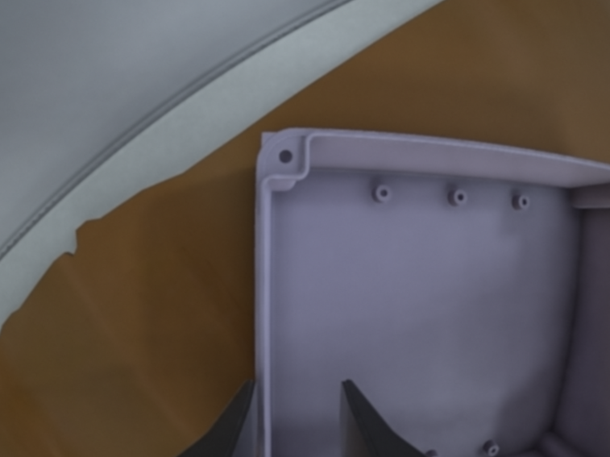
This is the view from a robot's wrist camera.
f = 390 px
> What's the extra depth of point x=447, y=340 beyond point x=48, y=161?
About 3.5 centimeters
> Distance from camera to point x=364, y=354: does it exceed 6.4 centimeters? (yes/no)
Yes
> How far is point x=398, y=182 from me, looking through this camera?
About 14.7 centimeters
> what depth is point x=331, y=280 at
About 14.6 centimeters
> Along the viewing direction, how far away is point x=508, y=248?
About 15.2 centimeters
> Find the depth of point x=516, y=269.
About 15.2 centimeters
